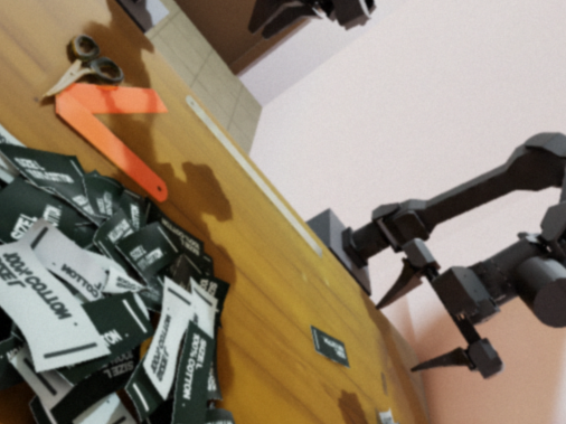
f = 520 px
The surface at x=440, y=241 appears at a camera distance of 127.8 cm.
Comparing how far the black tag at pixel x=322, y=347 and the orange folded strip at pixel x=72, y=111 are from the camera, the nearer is the orange folded strip.
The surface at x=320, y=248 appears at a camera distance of 89.6 cm.
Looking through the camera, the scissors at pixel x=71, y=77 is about 53.1 cm away.
